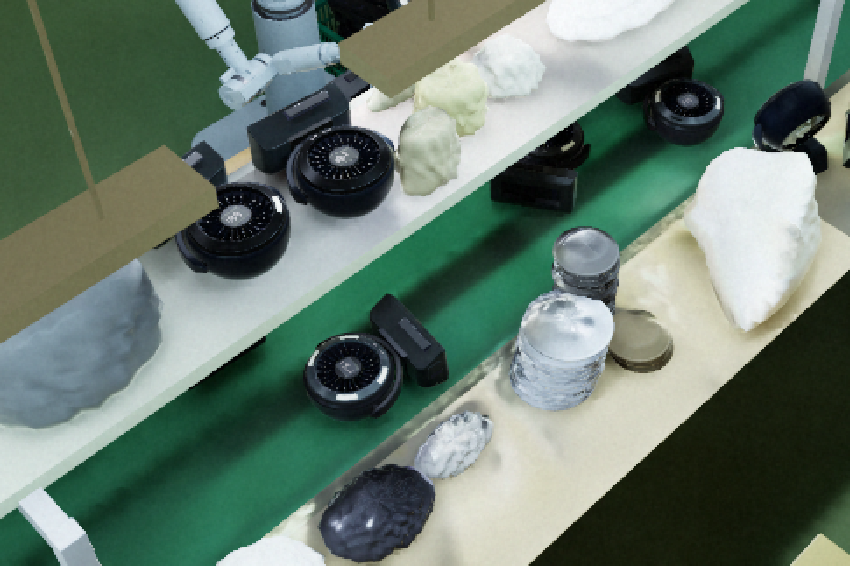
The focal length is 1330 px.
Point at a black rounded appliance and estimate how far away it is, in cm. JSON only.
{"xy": [330, 379], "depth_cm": 273.3}
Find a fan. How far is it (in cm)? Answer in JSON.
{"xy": [295, 135], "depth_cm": 248.0}
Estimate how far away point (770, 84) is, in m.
3.480
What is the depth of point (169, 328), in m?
2.274
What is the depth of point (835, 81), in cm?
348.4
